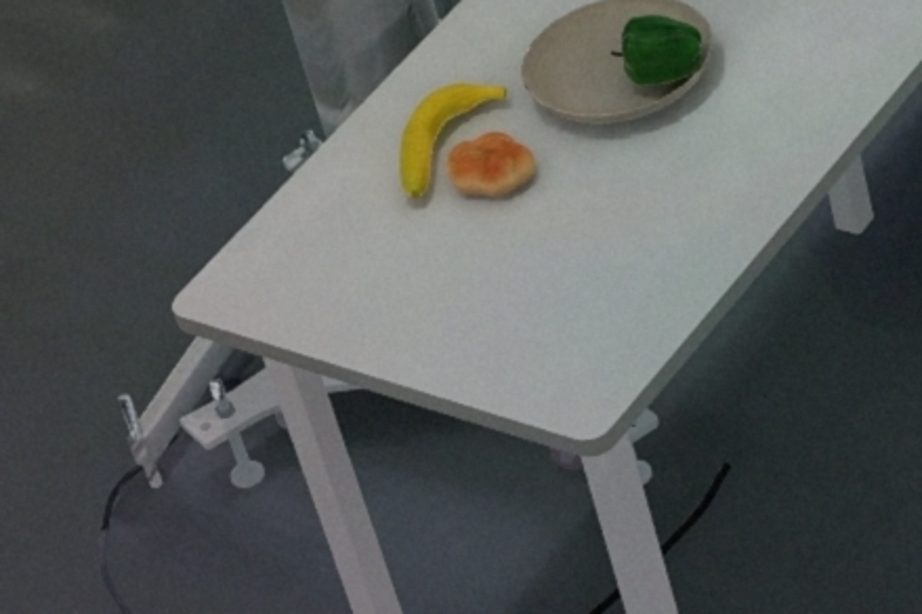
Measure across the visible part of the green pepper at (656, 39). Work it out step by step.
Real size ≈ 7.8 cm
Edge pixels: (656, 15), (656, 83)
Size in pixels = 83 − 15 = 68 px
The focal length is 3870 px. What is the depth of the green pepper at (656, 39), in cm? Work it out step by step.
Distance from the camera = focal length × real size ÷ size in pixels = 3870 × 7.8 ÷ 68 = 443.9 cm
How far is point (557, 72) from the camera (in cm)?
437.6
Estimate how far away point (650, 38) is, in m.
4.290
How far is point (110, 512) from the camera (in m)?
5.058
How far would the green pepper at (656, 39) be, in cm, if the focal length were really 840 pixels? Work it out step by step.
Distance from the camera = focal length × real size ÷ size in pixels = 840 × 7.8 ÷ 68 = 96.4 cm
